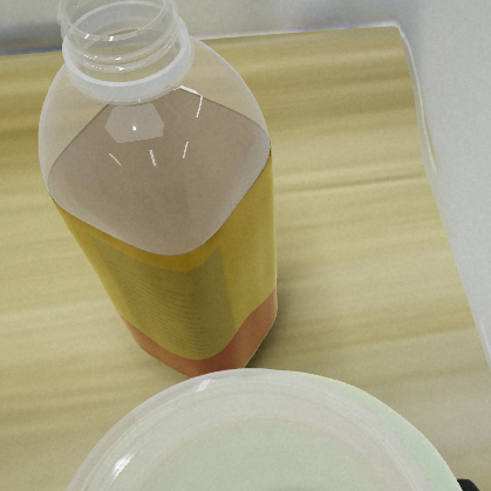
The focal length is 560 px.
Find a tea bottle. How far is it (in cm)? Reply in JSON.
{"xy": [140, 103], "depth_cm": 13.1}
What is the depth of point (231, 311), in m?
0.203
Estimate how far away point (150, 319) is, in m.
0.209
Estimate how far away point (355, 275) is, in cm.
28.8
